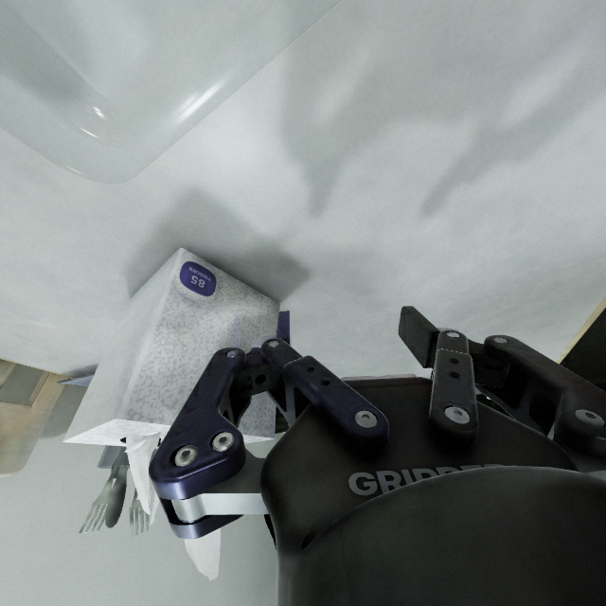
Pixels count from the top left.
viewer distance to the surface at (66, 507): 20.1 in
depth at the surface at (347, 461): 2.6 in
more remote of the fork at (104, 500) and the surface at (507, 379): The fork at (104, 500)
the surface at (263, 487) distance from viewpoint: 2.5 in
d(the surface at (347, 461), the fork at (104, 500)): 17.5 in
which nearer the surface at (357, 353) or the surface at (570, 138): The surface at (570, 138)
